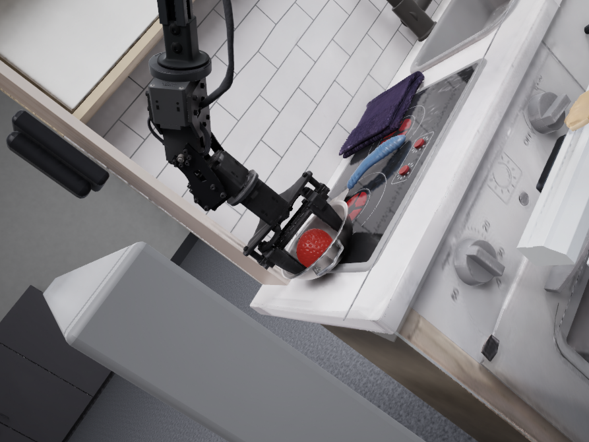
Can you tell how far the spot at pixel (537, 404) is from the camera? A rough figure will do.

Around 48 cm

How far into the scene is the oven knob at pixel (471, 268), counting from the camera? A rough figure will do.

Around 45 cm

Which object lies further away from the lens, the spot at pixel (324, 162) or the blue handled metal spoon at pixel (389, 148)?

The spot at pixel (324, 162)

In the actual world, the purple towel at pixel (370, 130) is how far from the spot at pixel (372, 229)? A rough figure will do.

Around 20 cm

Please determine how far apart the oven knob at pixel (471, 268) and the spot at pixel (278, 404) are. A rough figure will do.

Around 29 cm

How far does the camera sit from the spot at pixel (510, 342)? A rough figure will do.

Around 47 cm

